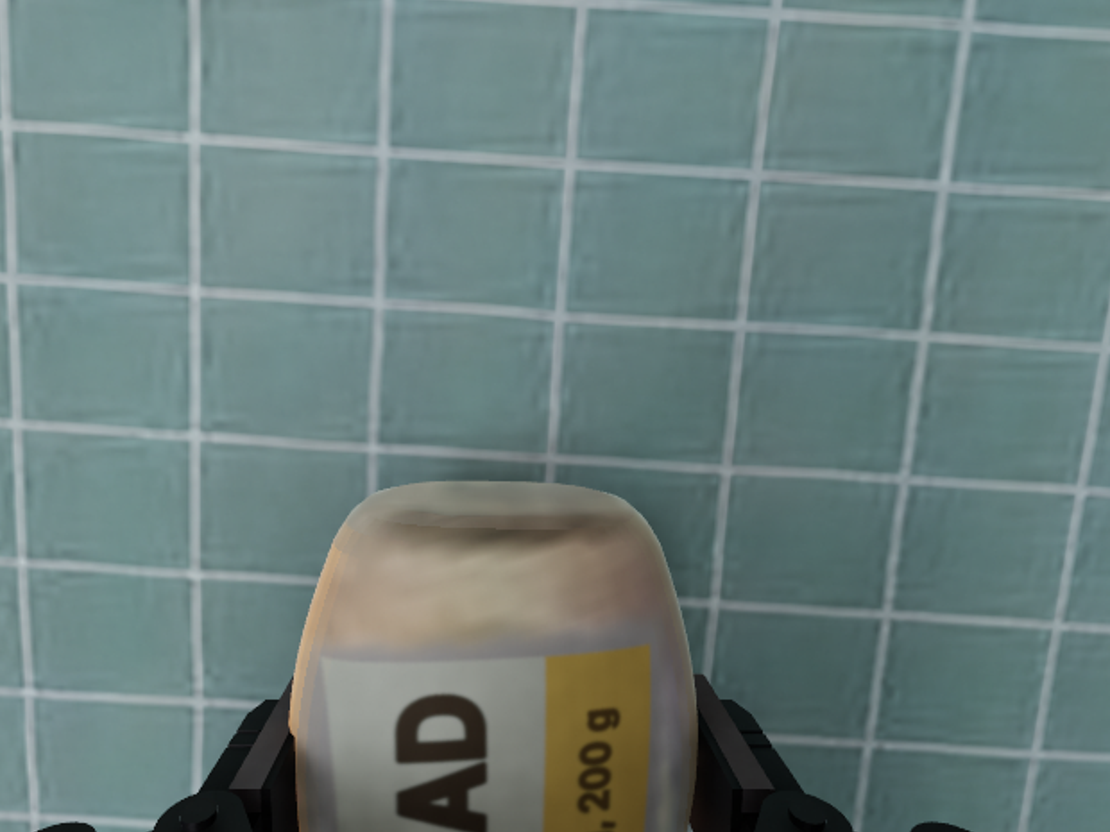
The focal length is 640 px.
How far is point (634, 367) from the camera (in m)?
0.168
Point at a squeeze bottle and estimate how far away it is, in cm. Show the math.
Pixel: (418, 741)
Edges: (290, 702), (696, 702)
Size in pixels = 696 - 290 = 406 px
Actual size ≈ 7.0 cm
Distance = focal length · actual size / size in pixels = 640 · 7.0 / 406 = 11.0 cm
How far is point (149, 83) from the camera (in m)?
0.159
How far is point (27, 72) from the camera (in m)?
0.159
